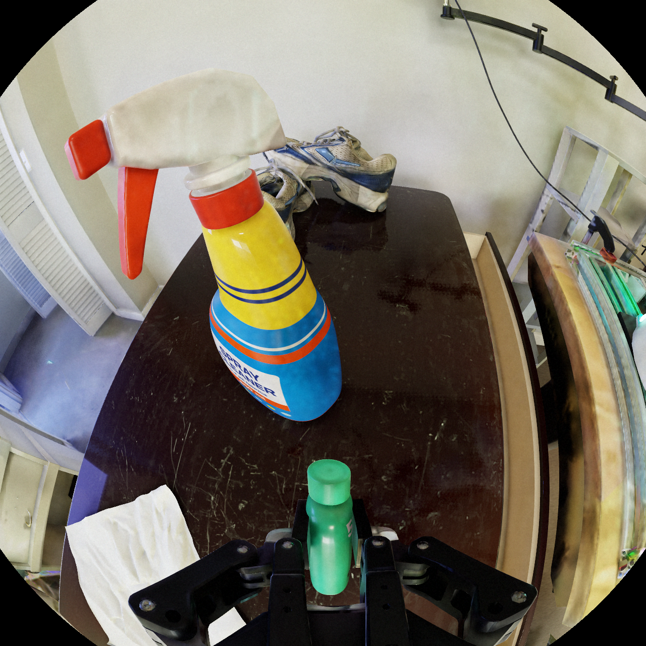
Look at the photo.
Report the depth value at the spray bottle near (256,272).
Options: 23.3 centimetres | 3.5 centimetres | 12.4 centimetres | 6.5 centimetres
12.4 centimetres
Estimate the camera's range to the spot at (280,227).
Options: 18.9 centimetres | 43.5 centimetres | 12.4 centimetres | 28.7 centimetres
12.4 centimetres
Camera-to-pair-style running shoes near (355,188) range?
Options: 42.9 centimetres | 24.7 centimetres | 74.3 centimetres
42.9 centimetres
